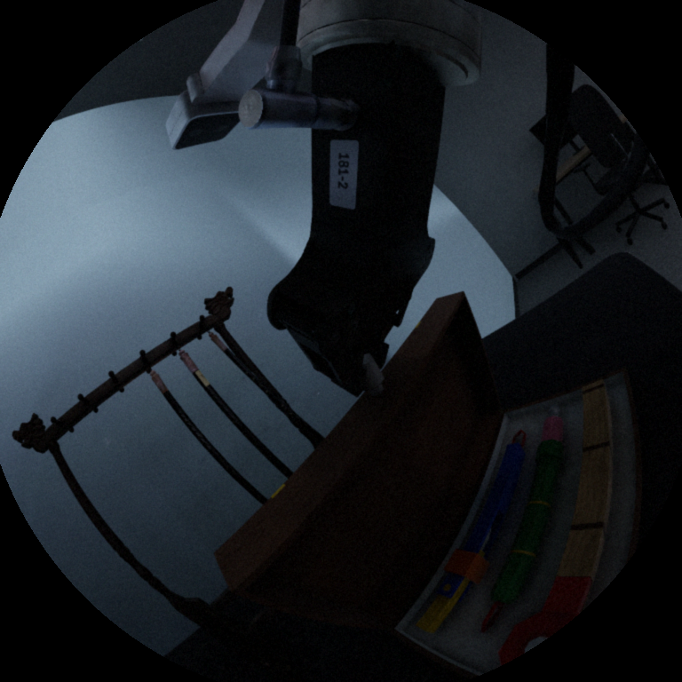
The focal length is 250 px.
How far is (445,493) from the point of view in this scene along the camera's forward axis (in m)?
0.20

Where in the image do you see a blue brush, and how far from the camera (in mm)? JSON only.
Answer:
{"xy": [483, 535], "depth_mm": 127}

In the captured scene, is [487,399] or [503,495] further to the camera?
[487,399]

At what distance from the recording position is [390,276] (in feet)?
0.28

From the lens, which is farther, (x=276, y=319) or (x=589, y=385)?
(x=589, y=385)

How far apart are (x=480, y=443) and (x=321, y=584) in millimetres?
209

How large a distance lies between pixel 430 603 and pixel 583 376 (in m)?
0.27

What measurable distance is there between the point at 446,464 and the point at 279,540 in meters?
0.18

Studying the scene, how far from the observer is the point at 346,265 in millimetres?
72

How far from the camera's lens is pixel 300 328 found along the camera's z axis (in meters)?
0.07

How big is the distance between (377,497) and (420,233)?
0.16 m

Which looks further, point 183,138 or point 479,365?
point 479,365

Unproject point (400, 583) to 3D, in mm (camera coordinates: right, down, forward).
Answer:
(50, 204, 135)

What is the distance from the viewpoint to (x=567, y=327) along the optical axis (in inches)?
10.24

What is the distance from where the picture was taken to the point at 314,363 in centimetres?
11.0

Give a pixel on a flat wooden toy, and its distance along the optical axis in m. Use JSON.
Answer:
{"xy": [599, 420], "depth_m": 0.108}

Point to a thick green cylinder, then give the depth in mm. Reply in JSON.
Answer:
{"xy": [543, 474], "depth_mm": 129}

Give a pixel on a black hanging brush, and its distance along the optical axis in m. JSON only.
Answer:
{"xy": [217, 339], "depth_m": 0.260}

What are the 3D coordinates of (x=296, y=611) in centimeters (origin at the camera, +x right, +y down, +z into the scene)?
(-2.2, 13.2, 6.9)

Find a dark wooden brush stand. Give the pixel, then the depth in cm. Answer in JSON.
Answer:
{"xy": [87, 403], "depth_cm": 14.8}

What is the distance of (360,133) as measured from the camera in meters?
0.05

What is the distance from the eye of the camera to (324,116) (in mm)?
38
